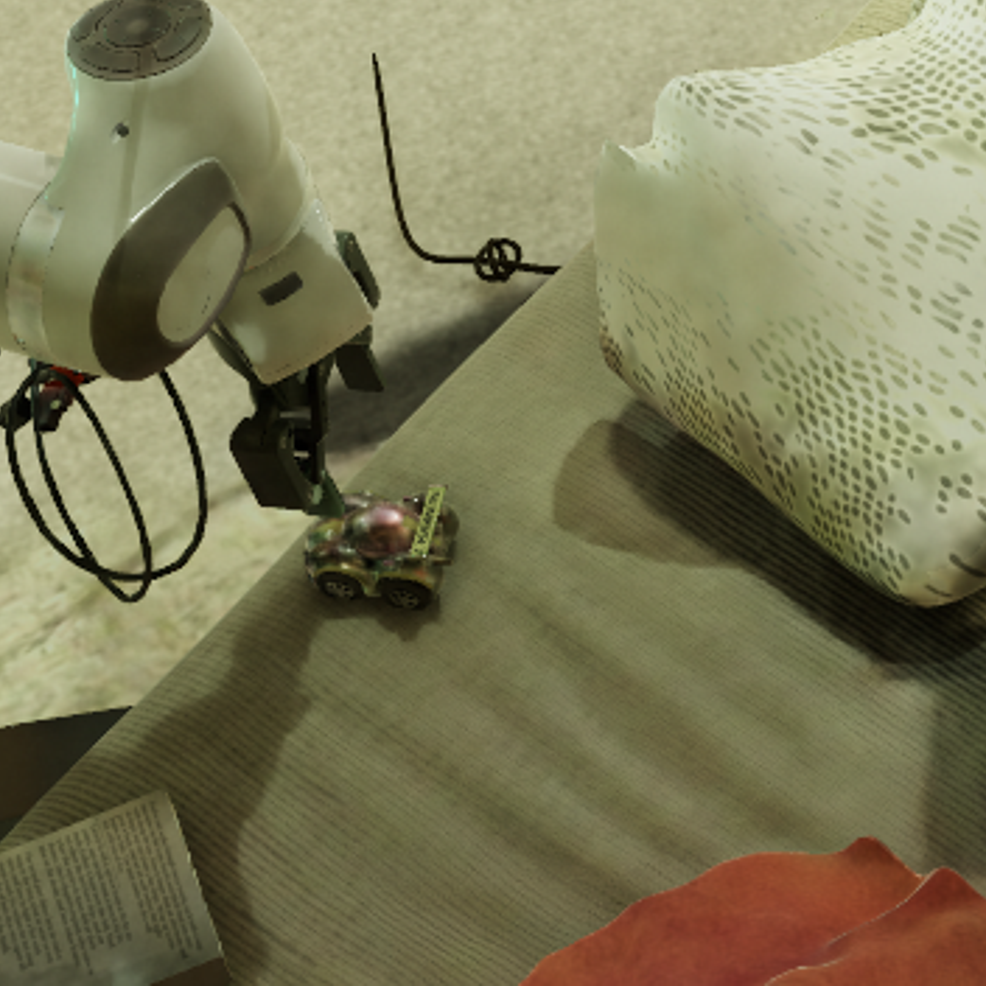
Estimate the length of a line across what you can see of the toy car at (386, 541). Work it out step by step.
True size ≈ 7.7 cm
Edges: (311, 530), (447, 550)
Size in pixels = sqrt((447 - 311)^2 + (550 - 530)^2) = 137 px
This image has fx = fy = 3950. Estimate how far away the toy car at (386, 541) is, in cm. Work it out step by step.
Distance from the camera = focal length * true size / size in pixels = 3950 * 7.7 / 137 = 222.0 cm
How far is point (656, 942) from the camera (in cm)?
192.4
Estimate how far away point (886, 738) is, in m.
2.097
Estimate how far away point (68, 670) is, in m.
2.645
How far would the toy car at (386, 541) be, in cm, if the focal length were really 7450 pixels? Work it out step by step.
Distance from the camera = focal length * true size / size in pixels = 7450 * 7.7 / 137 = 418.7 cm
